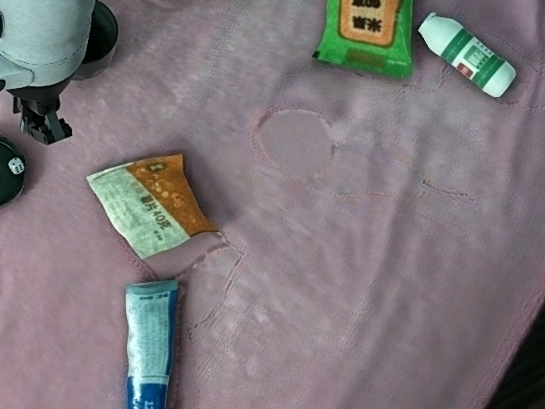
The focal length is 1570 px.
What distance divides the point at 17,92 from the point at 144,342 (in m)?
0.299

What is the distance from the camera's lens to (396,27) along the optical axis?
1.667 metres

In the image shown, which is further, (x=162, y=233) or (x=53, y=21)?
(x=162, y=233)

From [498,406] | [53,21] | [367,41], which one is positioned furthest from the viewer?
[498,406]

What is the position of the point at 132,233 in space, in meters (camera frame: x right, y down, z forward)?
(-0.138, 0.029, 1.540)

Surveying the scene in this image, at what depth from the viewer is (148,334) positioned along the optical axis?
1526 mm

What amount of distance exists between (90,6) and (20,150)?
36.8cm

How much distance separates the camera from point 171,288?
1553 mm

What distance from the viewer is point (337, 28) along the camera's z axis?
166.9 cm

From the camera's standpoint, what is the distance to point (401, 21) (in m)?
1.670

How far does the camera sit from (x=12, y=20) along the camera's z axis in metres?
1.220

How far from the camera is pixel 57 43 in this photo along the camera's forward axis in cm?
126.3

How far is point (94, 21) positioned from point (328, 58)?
248 mm

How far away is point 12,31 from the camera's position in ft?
4.055

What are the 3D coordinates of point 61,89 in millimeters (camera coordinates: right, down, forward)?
(-185, -101, 1374)

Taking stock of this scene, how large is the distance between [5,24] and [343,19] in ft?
1.728

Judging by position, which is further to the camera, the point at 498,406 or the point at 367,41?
the point at 498,406

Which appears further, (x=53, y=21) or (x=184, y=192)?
(x=184, y=192)

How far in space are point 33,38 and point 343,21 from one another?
20.00 inches

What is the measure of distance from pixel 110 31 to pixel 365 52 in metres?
0.271

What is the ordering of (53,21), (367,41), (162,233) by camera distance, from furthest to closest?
(367,41) > (162,233) > (53,21)

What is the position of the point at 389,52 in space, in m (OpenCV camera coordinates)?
(0.124, -0.160, 1.666)

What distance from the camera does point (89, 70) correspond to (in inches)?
62.23
